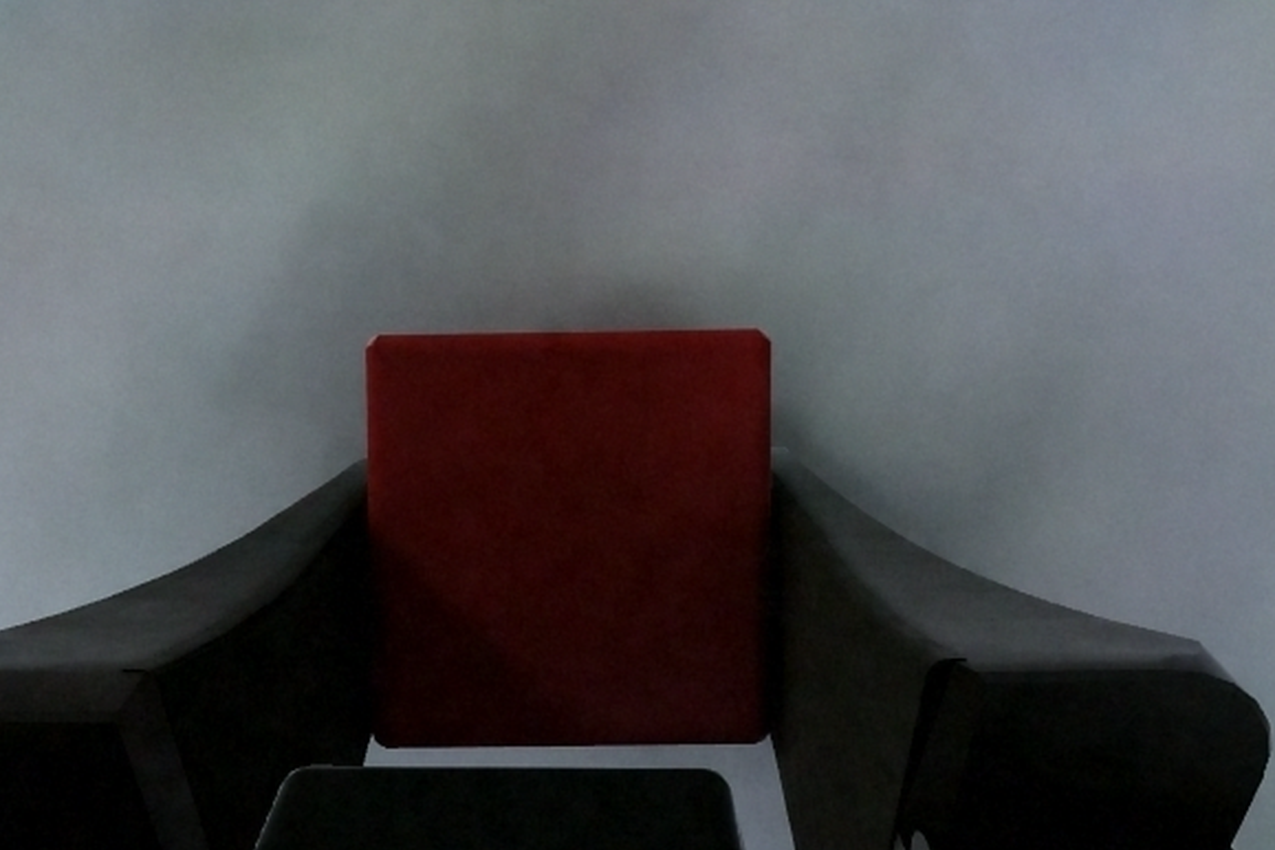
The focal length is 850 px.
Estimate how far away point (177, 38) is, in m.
0.15
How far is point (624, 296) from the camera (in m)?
0.15
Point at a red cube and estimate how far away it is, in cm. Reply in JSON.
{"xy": [505, 476], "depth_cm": 10.0}
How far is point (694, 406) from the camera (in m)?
0.10
